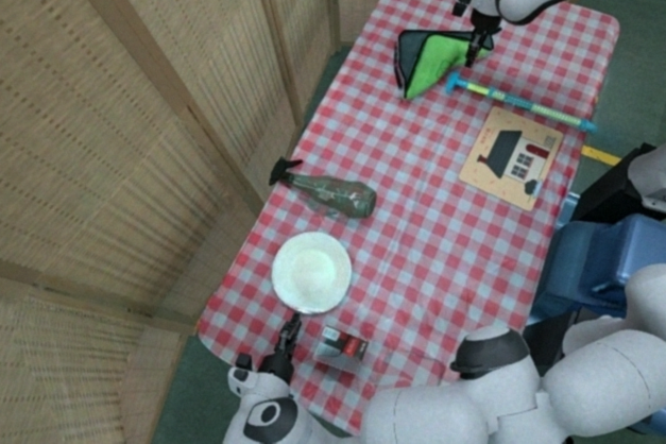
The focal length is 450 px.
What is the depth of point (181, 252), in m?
1.458
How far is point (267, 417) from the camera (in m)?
0.797
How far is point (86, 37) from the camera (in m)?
0.799
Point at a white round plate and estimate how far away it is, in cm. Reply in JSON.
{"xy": [300, 268], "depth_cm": 115.9}
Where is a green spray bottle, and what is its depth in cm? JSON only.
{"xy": [329, 195], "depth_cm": 115.3}
